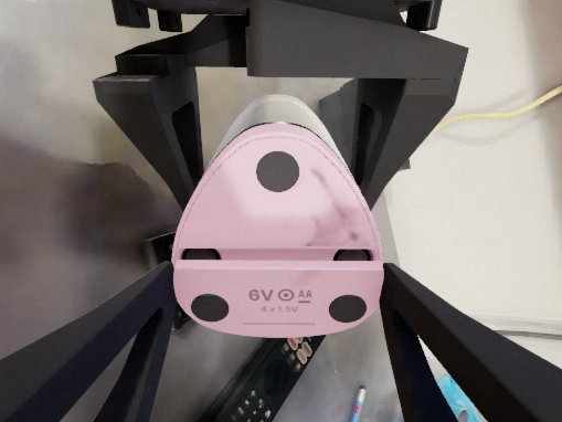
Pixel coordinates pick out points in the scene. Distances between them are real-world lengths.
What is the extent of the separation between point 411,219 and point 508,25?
0.258 m

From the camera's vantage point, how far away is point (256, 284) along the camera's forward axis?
10.8 centimetres

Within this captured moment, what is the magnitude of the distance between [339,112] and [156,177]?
0.231 m

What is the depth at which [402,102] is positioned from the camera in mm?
109

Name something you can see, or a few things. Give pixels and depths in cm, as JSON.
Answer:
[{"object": "blue pencil", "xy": [358, 408], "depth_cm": 37.0}, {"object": "pink pencil sharpener", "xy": [293, 189], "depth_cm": 10.2}, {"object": "yellow cable", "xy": [538, 101], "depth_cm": 33.9}, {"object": "pink cover", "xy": [243, 308], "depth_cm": 11.4}]

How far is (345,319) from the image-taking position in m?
0.116

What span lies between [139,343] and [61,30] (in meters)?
0.238

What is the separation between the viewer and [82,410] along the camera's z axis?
0.670 feet

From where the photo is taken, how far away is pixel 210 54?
5.68 inches

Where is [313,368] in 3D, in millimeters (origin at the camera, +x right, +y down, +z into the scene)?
(34, 165, 341)

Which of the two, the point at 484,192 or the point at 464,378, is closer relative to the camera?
the point at 464,378

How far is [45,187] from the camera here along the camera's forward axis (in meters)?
0.208

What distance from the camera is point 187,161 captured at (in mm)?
161

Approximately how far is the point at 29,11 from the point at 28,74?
4.4cm

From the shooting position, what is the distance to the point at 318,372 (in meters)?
0.345

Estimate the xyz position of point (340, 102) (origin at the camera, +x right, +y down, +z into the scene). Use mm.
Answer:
(71, -129, 385)

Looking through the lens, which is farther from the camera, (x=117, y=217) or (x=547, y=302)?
(x=547, y=302)

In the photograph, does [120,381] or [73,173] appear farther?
[73,173]
